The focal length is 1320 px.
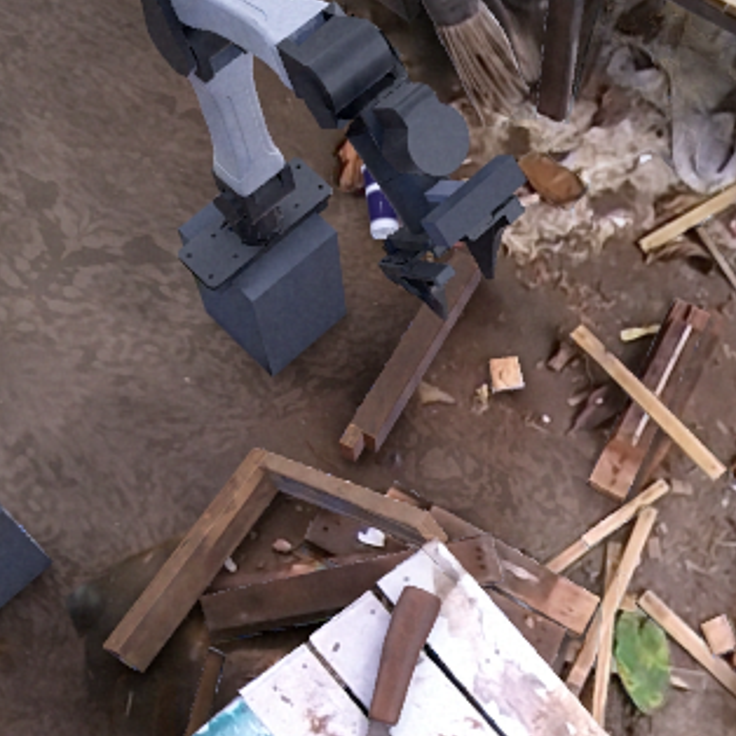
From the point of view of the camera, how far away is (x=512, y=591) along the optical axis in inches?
65.14

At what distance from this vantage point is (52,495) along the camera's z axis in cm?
176.6

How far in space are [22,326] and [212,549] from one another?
1.449 ft

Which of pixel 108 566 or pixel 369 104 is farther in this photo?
pixel 108 566

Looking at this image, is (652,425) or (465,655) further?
(652,425)

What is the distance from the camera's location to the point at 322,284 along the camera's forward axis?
1732 millimetres

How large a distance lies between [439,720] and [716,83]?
108.9cm

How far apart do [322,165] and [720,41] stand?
0.616m

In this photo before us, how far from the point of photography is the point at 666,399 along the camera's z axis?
1740 millimetres

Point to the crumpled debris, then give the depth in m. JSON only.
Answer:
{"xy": [610, 83], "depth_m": 1.989}

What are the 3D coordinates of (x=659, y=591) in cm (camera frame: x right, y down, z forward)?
(37.8, 29.0, 168.2)

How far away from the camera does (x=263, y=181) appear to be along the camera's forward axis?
4.883 feet

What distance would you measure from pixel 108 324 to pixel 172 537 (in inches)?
12.96

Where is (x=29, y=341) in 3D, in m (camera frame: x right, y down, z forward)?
(-0.470, -0.037, 1.860)

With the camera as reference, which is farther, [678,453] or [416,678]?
[678,453]

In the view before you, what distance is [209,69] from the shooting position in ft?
4.278

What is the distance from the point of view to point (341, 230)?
1.923 meters

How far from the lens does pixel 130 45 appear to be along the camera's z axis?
6.759 feet
